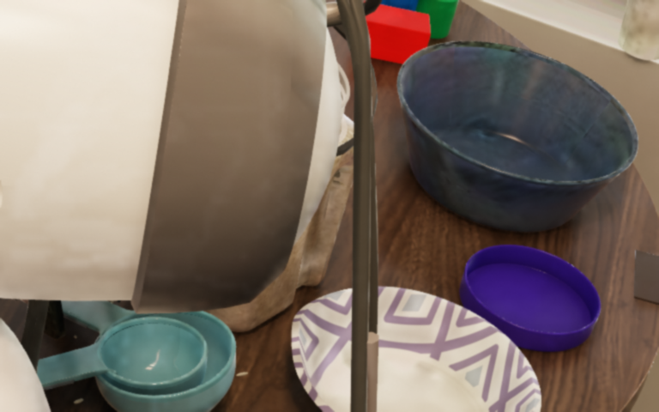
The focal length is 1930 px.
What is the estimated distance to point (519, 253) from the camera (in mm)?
1293

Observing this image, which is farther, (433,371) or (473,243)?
(473,243)

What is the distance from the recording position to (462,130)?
1.42 meters

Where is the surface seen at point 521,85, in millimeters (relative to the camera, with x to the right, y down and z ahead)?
(141, -88, 1418)

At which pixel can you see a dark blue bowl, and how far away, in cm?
[480, 128], 142.4 cm

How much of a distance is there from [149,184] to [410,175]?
2.950 feet

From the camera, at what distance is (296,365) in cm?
110.5

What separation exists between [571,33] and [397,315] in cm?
92.2

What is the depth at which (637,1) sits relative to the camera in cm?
200.4

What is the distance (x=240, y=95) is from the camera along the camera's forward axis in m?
0.47

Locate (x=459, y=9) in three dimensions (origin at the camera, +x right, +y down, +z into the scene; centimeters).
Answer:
(10.6, -16.1, 158.1)

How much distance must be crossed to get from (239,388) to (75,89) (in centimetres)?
68.7

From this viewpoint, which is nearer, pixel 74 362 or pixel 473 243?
pixel 74 362

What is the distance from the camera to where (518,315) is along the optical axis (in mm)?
1252

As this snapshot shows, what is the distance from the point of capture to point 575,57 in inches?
81.09

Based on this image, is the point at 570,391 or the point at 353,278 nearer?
the point at 353,278

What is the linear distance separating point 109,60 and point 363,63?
85mm

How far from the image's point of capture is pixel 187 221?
47.1cm
